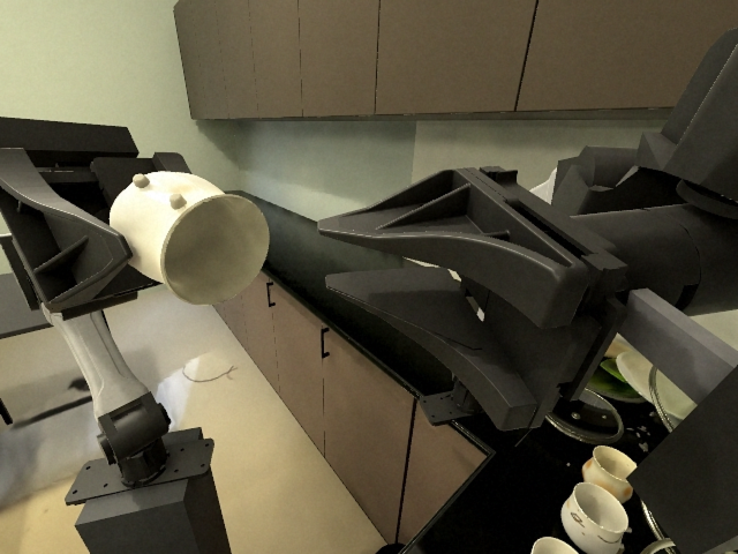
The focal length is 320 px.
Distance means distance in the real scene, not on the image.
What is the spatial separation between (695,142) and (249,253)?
0.23 metres

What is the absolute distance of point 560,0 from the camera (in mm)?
558

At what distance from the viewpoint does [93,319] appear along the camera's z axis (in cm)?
49.2

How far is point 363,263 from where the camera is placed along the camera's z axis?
4.665ft

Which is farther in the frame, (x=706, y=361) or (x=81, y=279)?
(x=81, y=279)

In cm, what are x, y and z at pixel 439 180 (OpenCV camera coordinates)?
(3.8, -5.1, 16.7)

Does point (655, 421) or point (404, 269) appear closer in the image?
point (404, 269)

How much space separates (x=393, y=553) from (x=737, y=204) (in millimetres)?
1210

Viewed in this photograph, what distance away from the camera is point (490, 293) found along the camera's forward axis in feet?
0.50

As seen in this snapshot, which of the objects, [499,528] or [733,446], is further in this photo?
[499,528]

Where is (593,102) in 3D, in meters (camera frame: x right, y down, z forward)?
(0.395, -0.307, 0.556)

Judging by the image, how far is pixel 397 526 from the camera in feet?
3.44

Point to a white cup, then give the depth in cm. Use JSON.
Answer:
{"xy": [177, 215], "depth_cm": 15.2}

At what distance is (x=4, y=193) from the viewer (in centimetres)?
18.7

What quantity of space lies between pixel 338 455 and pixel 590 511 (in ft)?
3.27

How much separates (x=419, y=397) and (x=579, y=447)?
1.029ft

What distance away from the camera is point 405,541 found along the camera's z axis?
102.7 cm

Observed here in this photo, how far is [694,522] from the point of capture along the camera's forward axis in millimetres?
99
